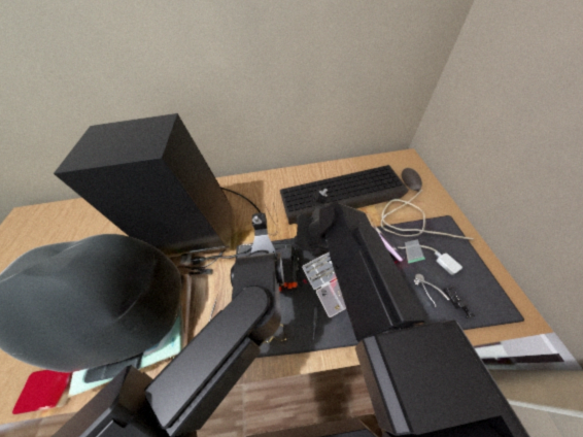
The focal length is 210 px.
Q1. For this image, determine the depth of the large dark-grey rounded form near (111,278).
A1. 32.3 cm

Q2. What's the difference between how far the black desk mat near (482,303) is and how far the black loudspeaker near (132,182) is from the camera?
A2. 7.6 cm

Q3. Which is closer to where the photo was taken from, the clear plastic case near (330,288) or the spot at pixel (224,224)?
A3. The clear plastic case near (330,288)

Q4. Let me check the distance from the black desk mat near (482,303) to the black loudspeaker near (132,182).
A4. 72.9 cm

Q5. Is the spot at pixel (7,418) nearer to the point the photo was taken from than the spot at pixel (71,210)? (yes/no)
A5. Yes

Q6. What is the Euclidean distance between the large dark-grey rounded form near (111,278) and the clear plastic case near (330,288)?
A6. 40.8 cm

Q7. Judging by depth only, is the spot at pixel (427,239) nearer to the viewer than the spot at pixel (217,22)? (yes/no)
A7. No

